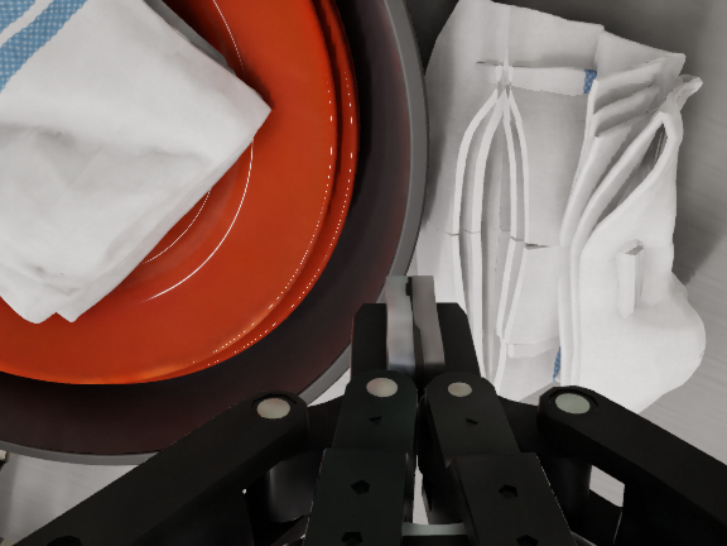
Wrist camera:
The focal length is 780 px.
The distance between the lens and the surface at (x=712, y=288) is 0.345 m.
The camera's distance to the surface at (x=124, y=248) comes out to 0.306 m.
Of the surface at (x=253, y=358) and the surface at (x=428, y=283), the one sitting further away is the surface at (x=253, y=358).
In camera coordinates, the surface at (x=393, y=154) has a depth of 0.304 m.
